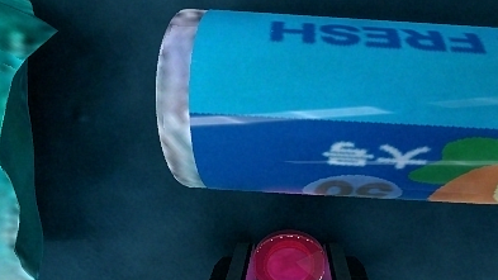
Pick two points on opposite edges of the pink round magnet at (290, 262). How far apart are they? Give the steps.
True span ≈ 2.8 cm
Endpoints: (253, 262), (324, 262)
Span in the image = 324 − 253 = 71 px
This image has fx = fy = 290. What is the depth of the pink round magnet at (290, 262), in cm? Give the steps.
Depth = focal length × true span / span in the image = 290 × 2.8 / 71 = 11.4 cm
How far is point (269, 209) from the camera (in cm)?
11.5
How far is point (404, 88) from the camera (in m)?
0.06
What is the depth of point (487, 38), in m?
0.06
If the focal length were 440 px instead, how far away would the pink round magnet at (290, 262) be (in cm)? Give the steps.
Depth = focal length × true span / span in the image = 440 × 2.8 / 71 = 17.4 cm
